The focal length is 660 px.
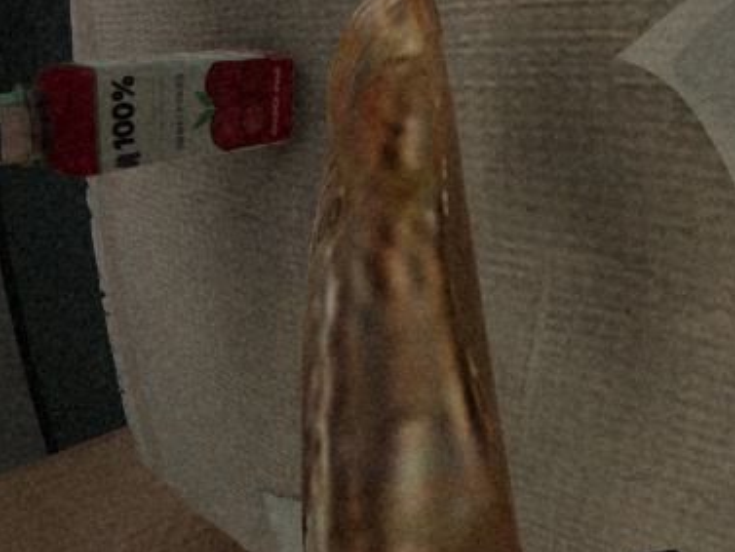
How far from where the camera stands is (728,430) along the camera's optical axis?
0.868ft

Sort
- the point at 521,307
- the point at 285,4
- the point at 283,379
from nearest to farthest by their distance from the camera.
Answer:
1. the point at 521,307
2. the point at 285,4
3. the point at 283,379

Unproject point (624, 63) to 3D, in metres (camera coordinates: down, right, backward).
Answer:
(-0.088, 0.110, -0.252)

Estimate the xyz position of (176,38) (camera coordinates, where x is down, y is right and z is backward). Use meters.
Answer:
(-0.183, -0.151, -0.474)

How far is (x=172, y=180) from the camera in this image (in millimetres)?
529

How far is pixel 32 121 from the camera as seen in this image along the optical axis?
0.933ft

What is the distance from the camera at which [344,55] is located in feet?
0.531

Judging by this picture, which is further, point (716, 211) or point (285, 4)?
point (285, 4)

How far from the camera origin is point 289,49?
0.390 meters

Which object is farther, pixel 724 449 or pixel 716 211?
pixel 724 449

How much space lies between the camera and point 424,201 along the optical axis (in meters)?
0.117

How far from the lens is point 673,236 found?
0.854 feet

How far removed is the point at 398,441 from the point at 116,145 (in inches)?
10.64

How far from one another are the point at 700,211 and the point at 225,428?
1.507 feet

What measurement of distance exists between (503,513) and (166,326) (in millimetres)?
568

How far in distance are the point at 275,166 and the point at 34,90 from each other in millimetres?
175

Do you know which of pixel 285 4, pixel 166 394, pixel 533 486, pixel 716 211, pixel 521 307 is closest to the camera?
pixel 716 211

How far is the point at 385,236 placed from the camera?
11.8cm

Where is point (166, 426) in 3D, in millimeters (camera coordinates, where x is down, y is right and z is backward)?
(167, -216, -680)

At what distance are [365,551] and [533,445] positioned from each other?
276mm

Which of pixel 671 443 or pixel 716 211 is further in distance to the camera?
pixel 671 443

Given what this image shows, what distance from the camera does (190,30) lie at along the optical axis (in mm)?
459

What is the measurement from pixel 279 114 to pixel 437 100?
282 millimetres
